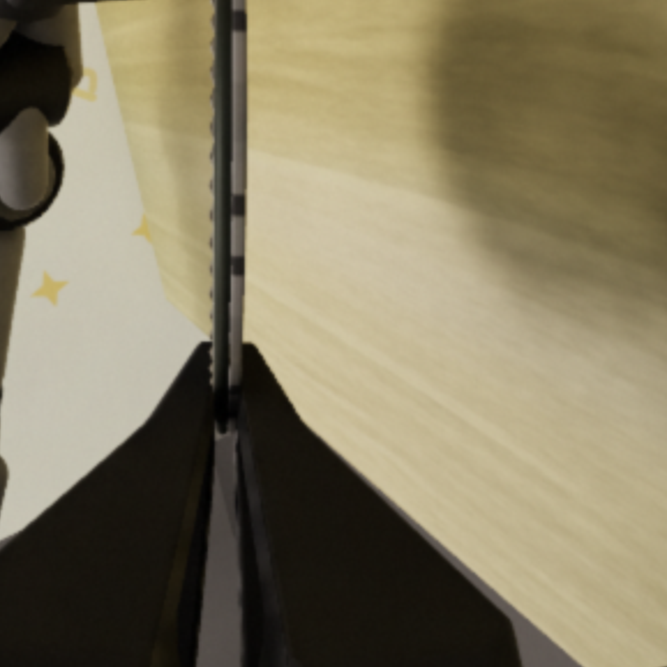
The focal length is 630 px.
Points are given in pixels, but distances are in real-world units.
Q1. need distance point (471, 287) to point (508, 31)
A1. About 8.5 centimeters

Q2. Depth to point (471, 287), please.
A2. About 20.7 centimeters

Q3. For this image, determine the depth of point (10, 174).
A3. About 27.6 centimeters

